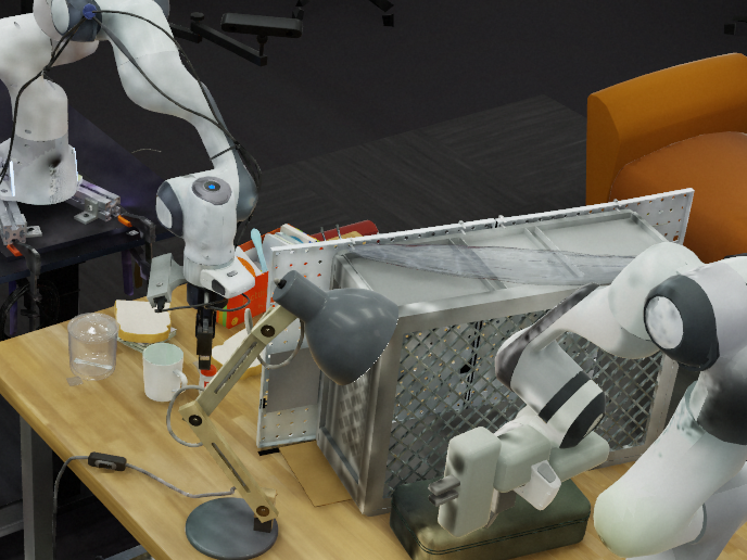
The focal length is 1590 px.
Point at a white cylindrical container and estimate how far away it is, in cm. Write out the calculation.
Position in the image: (156, 379)
Opposite edges: (163, 343), (166, 401)
Apparent size = sqrt((166 - 163)**2 + (401 - 343)**2) = 58 px
Actual size ~ 10.6 cm
Depth = focal length * actual size / apparent size = 1590 * 10.6 / 58 = 290.6 cm
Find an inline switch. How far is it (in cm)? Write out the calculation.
Position in the image: (109, 462)
Opposite edges: (88, 458), (125, 464)
Apparent size = sqrt((125 - 88)**2 + (464 - 458)**2) = 37 px
Actual size ~ 6.5 cm
Depth = focal length * actual size / apparent size = 1590 * 6.5 / 37 = 279.3 cm
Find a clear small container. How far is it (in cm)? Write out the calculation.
Position in the image: (91, 364)
Opposite edges: (69, 356), (116, 357)
Apparent size = sqrt((116 - 69)**2 + (357 - 356)**2) = 47 px
Actual size ~ 8.4 cm
Depth = focal length * actual size / apparent size = 1590 * 8.4 / 47 = 284.2 cm
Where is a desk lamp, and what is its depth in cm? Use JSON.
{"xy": [371, 317], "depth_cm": 228.4}
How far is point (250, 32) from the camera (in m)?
3.386
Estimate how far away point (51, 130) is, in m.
3.190
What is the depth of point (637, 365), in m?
2.706
